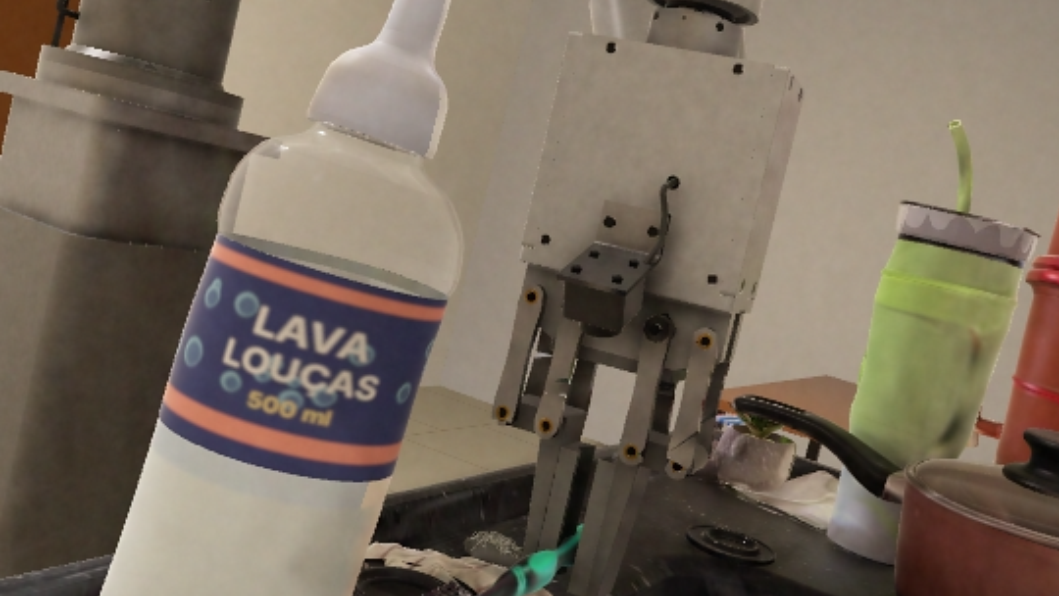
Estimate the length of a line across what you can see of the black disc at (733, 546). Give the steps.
Physical size ≈ 6.5 cm
Endpoints: (686, 531), (774, 560)
Size in pixels = √((774 - 686)² + (560 - 531)²) = 93 px
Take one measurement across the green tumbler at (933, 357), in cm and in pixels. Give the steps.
Physical size ≈ 9.5 cm
Endpoints: (869, 341), (993, 372)
Size in pixels = √((993 - 869)² + (372 - 341)²) = 128 px
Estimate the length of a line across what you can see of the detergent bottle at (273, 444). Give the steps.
Physical size ≈ 5.7 cm
Endpoints: (161, 406), (389, 483)
Size in pixels = √((389 - 161)² + (483 - 406)²) = 241 px
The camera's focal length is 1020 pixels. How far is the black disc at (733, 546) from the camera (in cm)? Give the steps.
Depth = focal length × physical size / size in pixels = 1020 × 6.5 / 93 = 71.3 cm
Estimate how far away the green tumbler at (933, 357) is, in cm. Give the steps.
Depth = focal length × physical size / size in pixels = 1020 × 9.5 / 128 = 75.7 cm
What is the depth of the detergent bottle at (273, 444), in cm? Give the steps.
Depth = focal length × physical size / size in pixels = 1020 × 5.7 / 241 = 24.1 cm
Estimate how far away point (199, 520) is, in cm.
23.7
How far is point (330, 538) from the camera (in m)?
0.25
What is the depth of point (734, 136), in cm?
38.2
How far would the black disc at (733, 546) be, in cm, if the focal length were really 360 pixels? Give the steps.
Depth = focal length × physical size / size in pixels = 360 × 6.5 / 93 = 25.2 cm
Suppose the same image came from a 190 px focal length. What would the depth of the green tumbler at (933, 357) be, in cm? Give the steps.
Depth = focal length × physical size / size in pixels = 190 × 9.5 / 128 = 14.1 cm
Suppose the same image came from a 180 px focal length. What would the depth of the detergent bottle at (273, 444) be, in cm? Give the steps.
Depth = focal length × physical size / size in pixels = 180 × 5.7 / 241 = 4.3 cm
